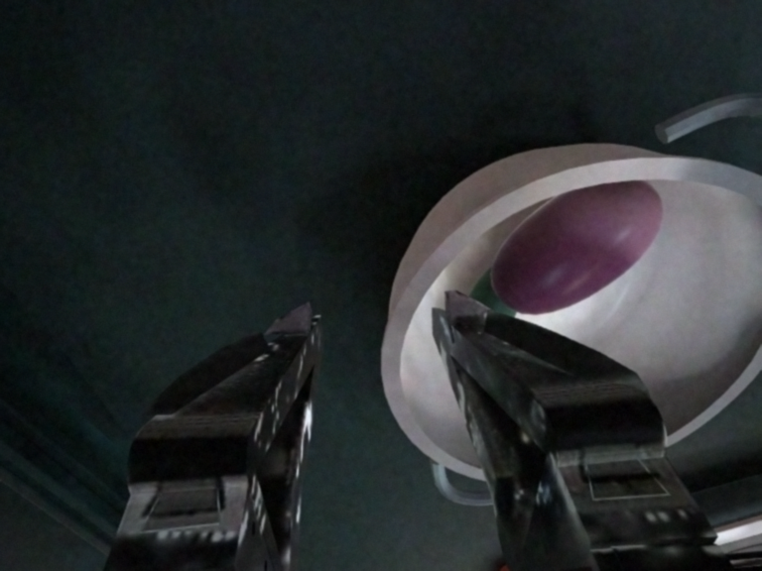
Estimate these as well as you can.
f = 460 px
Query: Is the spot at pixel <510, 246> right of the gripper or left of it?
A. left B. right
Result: B.
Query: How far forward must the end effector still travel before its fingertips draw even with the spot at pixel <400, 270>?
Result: 0.007 m
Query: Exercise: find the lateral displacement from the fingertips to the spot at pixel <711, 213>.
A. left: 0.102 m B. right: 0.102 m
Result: B.
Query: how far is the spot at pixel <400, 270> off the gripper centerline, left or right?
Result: right: 0.005 m
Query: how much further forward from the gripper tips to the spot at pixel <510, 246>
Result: 0.019 m
